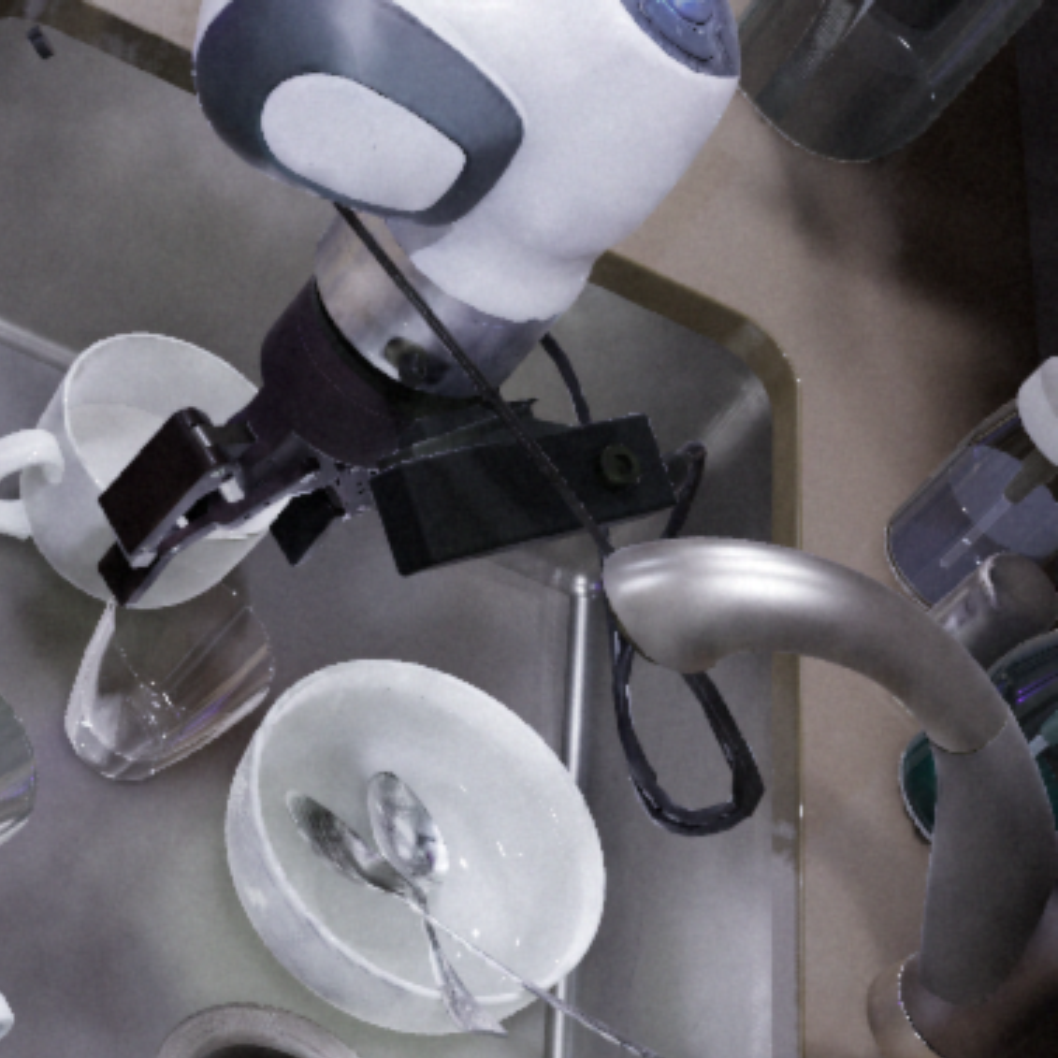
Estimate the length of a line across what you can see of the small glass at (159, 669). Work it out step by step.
Real size ≈ 9.3 cm
Endpoints: (67, 731), (252, 608)
Size in the image = √((252 - 67)² + (731 - 608)²) = 222 px
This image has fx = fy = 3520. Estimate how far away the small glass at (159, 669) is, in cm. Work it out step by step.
Distance = focal length · real size / size in the image = 3520 · 9.3 / 222 = 147.5 cm
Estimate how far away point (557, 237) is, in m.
1.215
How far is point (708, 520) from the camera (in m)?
1.612
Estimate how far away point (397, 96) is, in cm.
115.9
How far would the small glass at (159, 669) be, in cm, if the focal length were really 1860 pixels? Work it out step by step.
Distance = focal length · real size / size in the image = 1860 · 9.3 / 222 = 77.9 cm
